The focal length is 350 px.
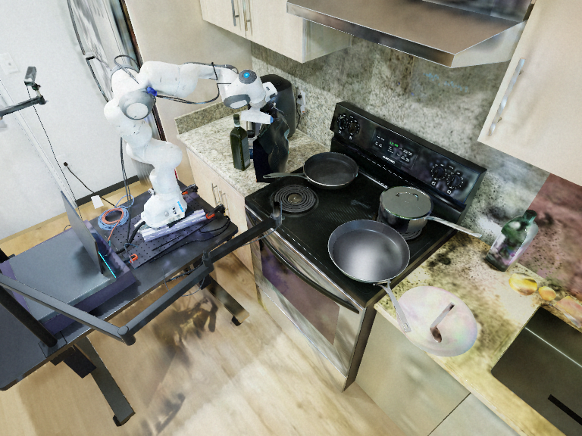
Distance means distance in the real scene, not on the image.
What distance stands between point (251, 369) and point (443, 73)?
176.0 cm

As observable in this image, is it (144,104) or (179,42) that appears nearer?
(144,104)

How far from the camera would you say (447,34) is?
2.839 ft

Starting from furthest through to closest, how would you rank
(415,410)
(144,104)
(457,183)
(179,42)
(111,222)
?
(179,42)
(111,222)
(415,410)
(457,183)
(144,104)

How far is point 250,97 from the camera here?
1436 mm

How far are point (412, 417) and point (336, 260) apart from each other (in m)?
0.839

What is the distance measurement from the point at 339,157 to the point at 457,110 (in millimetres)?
630

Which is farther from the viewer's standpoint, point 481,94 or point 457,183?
point 457,183

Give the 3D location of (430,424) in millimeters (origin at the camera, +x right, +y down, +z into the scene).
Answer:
(589, 870, 1474)

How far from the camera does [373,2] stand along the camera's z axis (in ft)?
3.348

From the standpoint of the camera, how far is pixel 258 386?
6.339 ft

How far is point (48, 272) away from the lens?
1.430m

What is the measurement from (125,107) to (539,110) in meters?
1.212

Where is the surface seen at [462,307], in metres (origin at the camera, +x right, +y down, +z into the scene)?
(0.627, 0.328, 1.278)

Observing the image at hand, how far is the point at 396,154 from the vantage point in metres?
1.559

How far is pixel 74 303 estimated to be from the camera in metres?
1.345

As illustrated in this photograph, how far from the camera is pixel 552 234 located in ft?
4.210
